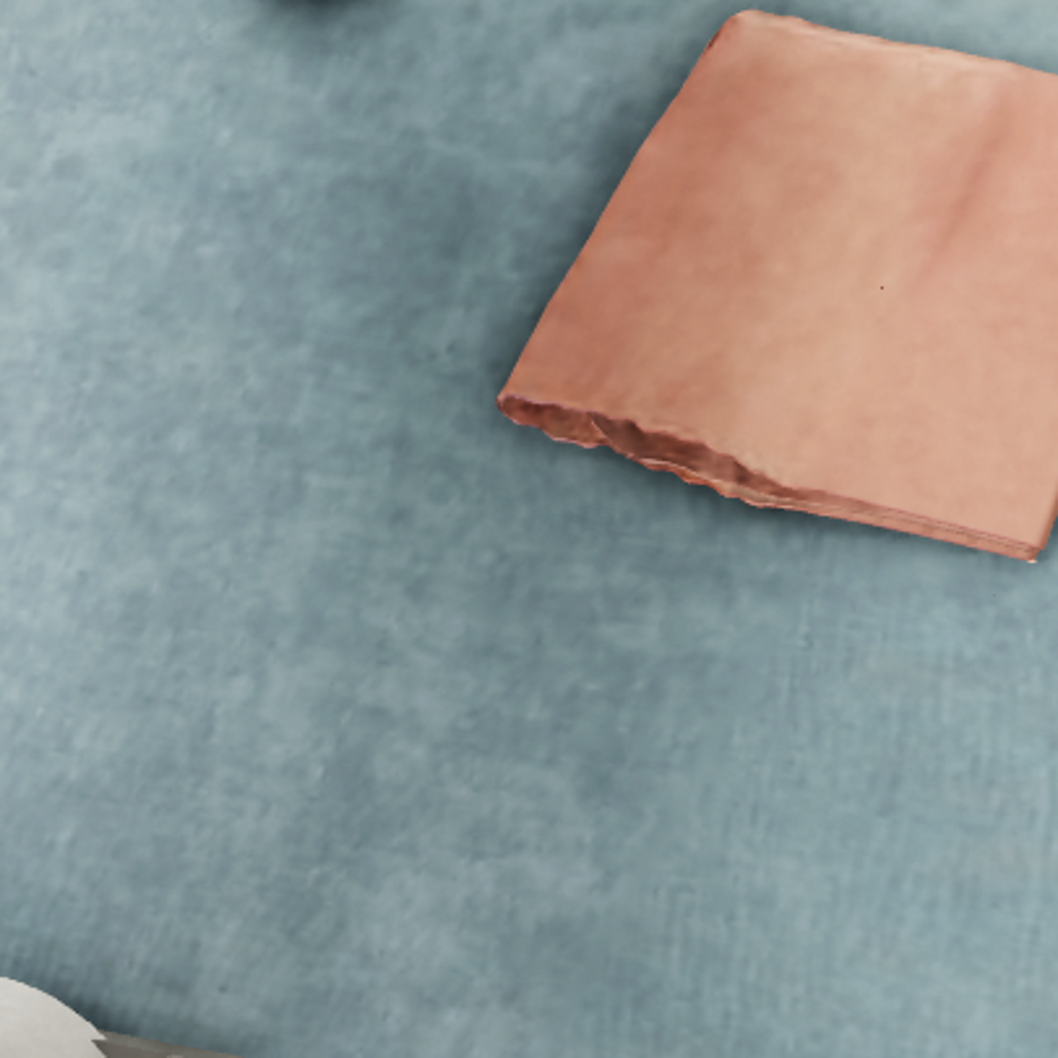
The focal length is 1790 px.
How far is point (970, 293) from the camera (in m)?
0.541
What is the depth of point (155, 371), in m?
0.586
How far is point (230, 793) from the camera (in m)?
0.545
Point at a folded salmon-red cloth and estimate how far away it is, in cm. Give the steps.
Position in the image: (996, 254)
Endpoints: (764, 505), (917, 44)
Span in pixels = √((917 - 764)² + (505 - 44)²) = 486 px
Physical span ≈ 15.5 cm
Distance from the camera = focal length · physical span / span in pixels = 1790 · 15.5 / 486 = 57.1 cm
